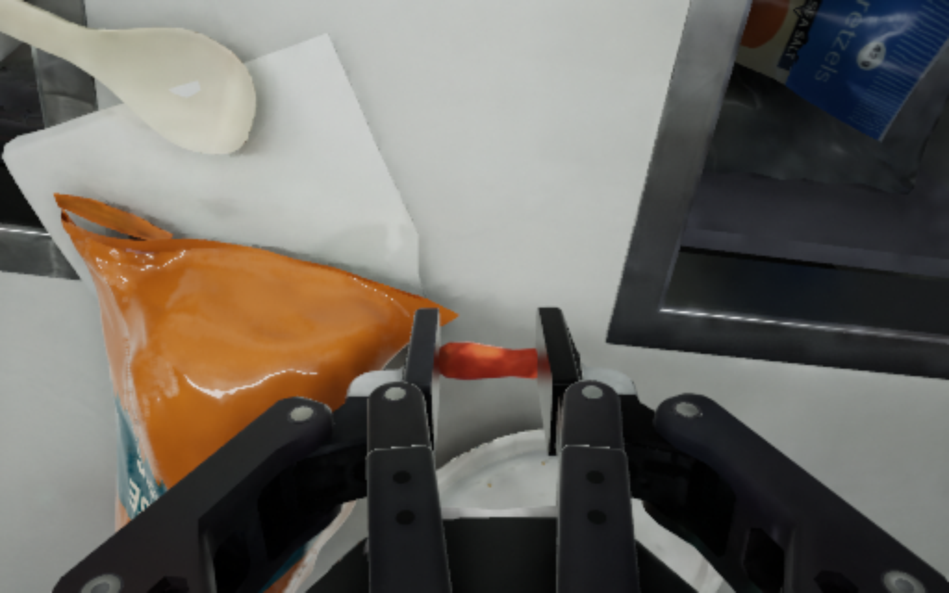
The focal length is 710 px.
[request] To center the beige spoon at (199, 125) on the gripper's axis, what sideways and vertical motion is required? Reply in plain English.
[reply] It needs 92 mm left and 43 mm up.
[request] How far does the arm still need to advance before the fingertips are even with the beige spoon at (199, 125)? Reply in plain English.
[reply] About 61 mm along the axis.
